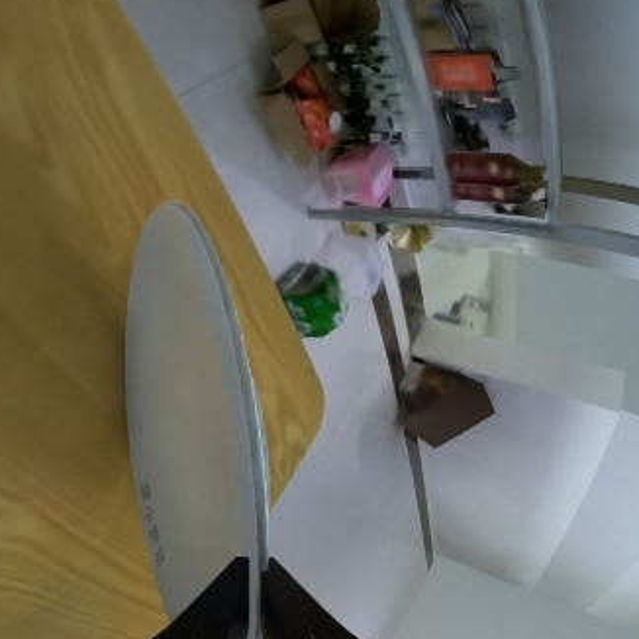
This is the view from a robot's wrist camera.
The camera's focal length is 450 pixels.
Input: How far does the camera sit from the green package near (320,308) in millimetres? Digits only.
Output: 1544
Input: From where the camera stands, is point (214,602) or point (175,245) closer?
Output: point (214,602)
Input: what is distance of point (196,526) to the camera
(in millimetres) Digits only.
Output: 207
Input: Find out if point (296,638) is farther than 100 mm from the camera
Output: No.
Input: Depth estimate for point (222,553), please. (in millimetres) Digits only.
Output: 171
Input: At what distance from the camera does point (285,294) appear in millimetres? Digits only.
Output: 1599
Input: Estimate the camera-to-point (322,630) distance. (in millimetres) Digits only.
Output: 68
